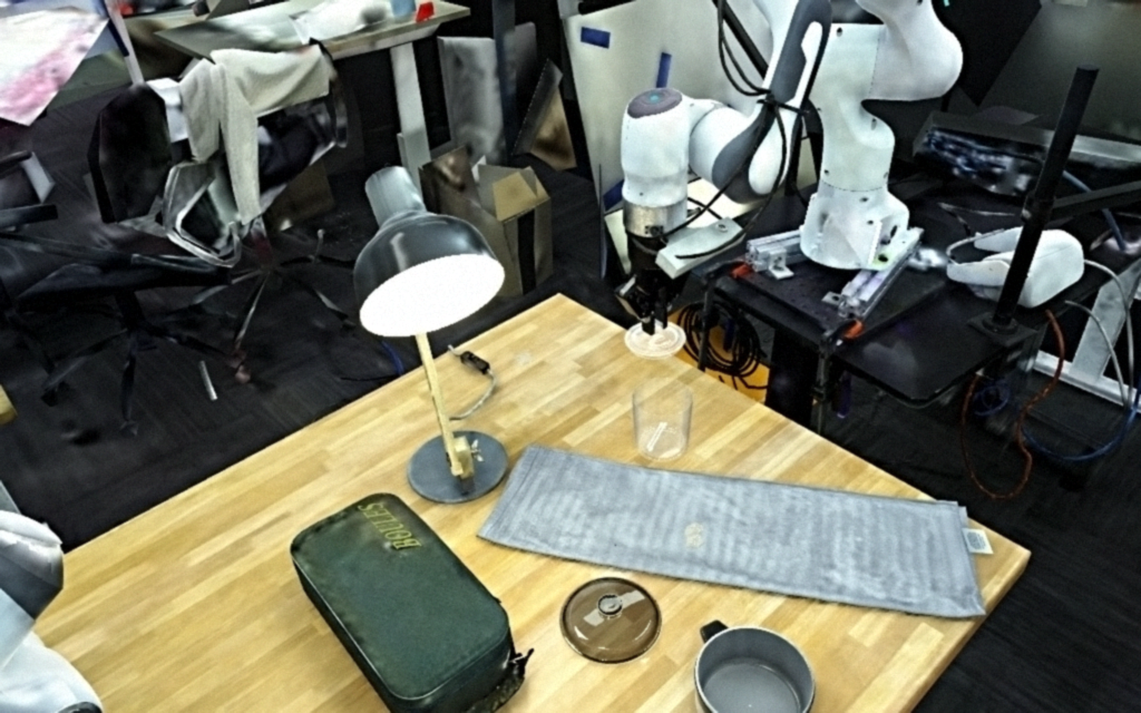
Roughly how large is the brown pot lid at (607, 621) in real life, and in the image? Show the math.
True size ≈ 12.5 cm
Edges: (559, 621), (662, 621)
Size in the image = 662 - 559 = 103 px
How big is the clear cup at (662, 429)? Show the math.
True size ≈ 12.4 cm
Edges: (662, 377), (662, 462)
Size in the image = 462 - 377 = 85 px
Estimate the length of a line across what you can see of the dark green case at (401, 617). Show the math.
True size ≈ 16.4 cm
Edges: (349, 655), (469, 570)
Size in the image = sqrt((469 - 349)^2 + (655 - 570)^2) = 147 px
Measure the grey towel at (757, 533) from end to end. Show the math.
True size ≈ 62.7 cm
Edges: (499, 498), (974, 563)
Size in the image = sqrt((974 - 499)^2 + (563 - 498)^2) = 479 px
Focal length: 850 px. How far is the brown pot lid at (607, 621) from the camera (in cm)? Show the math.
Depth = focal length * true size / size in the image = 850 * 12.5 / 103 = 103.2 cm
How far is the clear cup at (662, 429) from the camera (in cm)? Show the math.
Depth = focal length * true size / size in the image = 850 * 12.4 / 85 = 124.0 cm
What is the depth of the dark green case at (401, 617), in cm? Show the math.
Depth = focal length * true size / size in the image = 850 * 16.4 / 147 = 94.8 cm
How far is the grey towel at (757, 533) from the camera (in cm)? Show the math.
Depth = focal length * true size / size in the image = 850 * 62.7 / 479 = 111.3 cm
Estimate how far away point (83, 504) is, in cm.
228.1
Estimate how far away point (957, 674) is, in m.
1.757
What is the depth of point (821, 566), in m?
1.072
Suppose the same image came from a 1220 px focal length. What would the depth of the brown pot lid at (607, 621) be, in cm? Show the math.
Depth = focal length * true size / size in the image = 1220 * 12.5 / 103 = 148.1 cm
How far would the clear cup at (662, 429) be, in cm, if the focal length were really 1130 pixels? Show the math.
Depth = focal length * true size / size in the image = 1130 * 12.4 / 85 = 164.8 cm
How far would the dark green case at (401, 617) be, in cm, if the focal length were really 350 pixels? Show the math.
Depth = focal length * true size / size in the image = 350 * 16.4 / 147 = 39.0 cm
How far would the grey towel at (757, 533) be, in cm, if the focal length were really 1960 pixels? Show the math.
Depth = focal length * true size / size in the image = 1960 * 62.7 / 479 = 256.6 cm
